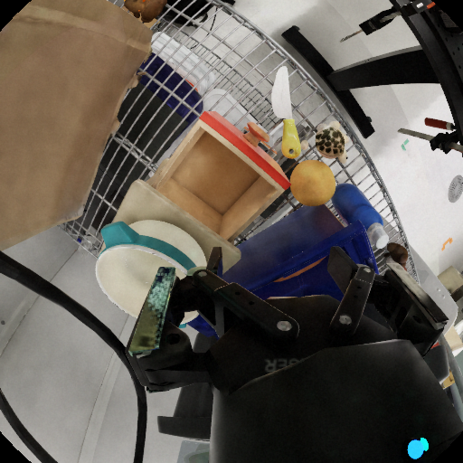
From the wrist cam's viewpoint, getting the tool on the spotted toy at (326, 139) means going up.
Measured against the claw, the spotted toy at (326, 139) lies right.
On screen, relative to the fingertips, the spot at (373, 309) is lower.
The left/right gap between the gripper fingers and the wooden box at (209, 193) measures 0.07 m to the left.
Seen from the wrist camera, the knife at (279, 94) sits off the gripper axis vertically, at 0.16 m up.
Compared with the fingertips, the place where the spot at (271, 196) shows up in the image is higher.
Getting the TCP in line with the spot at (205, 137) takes 0.08 m to the left and 0.10 m up.
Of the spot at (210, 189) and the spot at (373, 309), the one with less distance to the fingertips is the spot at (210, 189).
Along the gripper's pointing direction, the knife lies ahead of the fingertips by 0.13 m.
